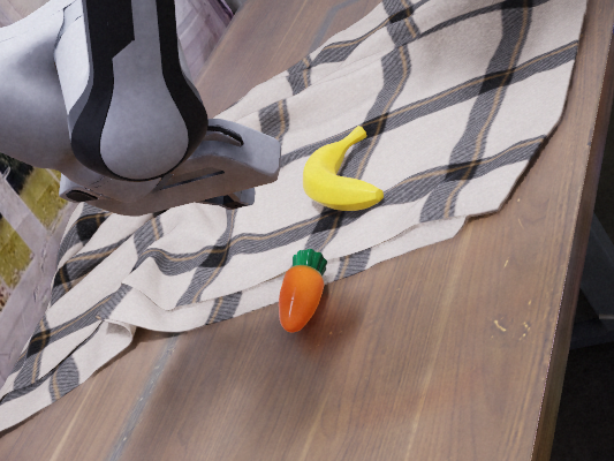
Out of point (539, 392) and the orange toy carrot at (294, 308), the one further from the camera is the orange toy carrot at (294, 308).
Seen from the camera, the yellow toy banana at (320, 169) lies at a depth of 1.37 meters.
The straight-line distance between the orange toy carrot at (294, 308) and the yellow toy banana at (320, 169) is 0.22 meters.
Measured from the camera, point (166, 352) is 1.35 meters away.
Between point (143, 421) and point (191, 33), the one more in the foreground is point (143, 421).
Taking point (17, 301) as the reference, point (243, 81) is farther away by 0.27 meters.
